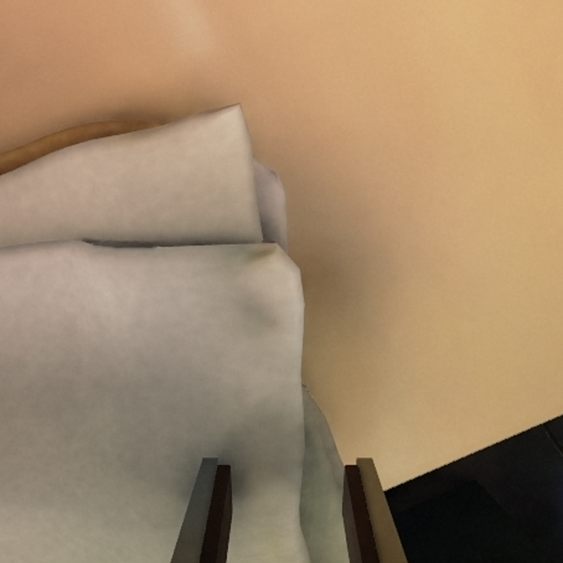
[request] Compare the depth of the folded white towel at pixel (x=140, y=191) and pixel (x=527, y=17); which is closer to the camera?
[reply] The folded white towel at pixel (x=140, y=191).
[request] What distance is pixel (x=454, y=306) from the camera at? Measure in centimeters. A rough figure will do. Don't use digits.
[reply] Twenty-four centimetres.
[request] Tell me the depth offset from pixel (x=542, y=251) to pixel (x=474, y=496). Measure in centimeters. A rough figure will do. Don't use digits.
[reply] Ninety-four centimetres.
[request] How far does the camera sit from pixel (x=26, y=494)? Measure in centimeters. A rough figure will do. Don't use digits.
[reply] Twelve centimetres.
[request] Checking: how far is pixel (x=413, y=187) from my camera right now? Measure in centimeters. A rough figure will do. Don't use digits.
[reply] Twenty-two centimetres.
[request] Distance of pixel (x=361, y=382) from the lens? Measure in centimeters. A rough figure will do. Don't use digits.
[reply] Twenty-three centimetres.
[request] Distance, the folded white towel at pixel (x=140, y=191) to pixel (x=454, y=306)? Measure in centimeters. A rough figure will do. Don't use digits.
[reply] Eighteen centimetres.
[request] How much distance lies between pixel (x=361, y=382) and pixel (x=474, y=496), point to point? Measure in centimeters. A rough figure will do. Don't use digits.
[reply] One hundred sixteen centimetres.
